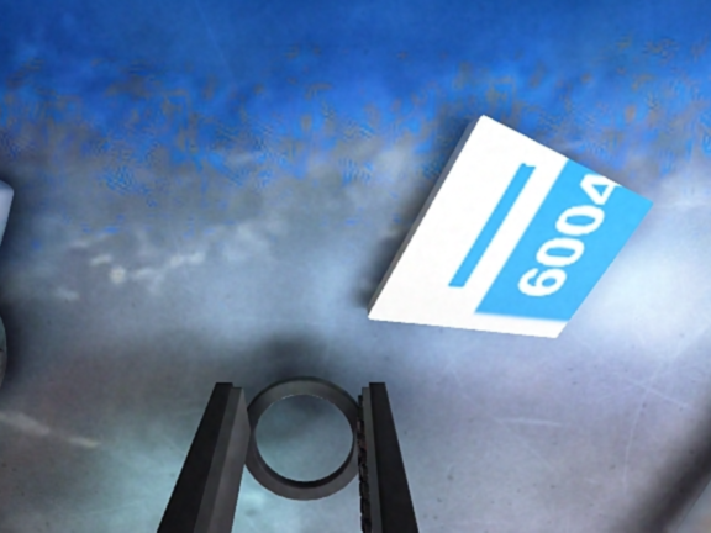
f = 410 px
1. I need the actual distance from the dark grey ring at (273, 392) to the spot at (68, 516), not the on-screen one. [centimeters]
10.3 centimeters
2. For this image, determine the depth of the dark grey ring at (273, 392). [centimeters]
12.1 centimeters
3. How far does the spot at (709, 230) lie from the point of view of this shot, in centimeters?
14.5 centimeters
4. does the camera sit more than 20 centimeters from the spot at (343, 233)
no
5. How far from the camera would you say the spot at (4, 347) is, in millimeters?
129 millimeters
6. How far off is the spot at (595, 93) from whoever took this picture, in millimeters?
136 millimeters
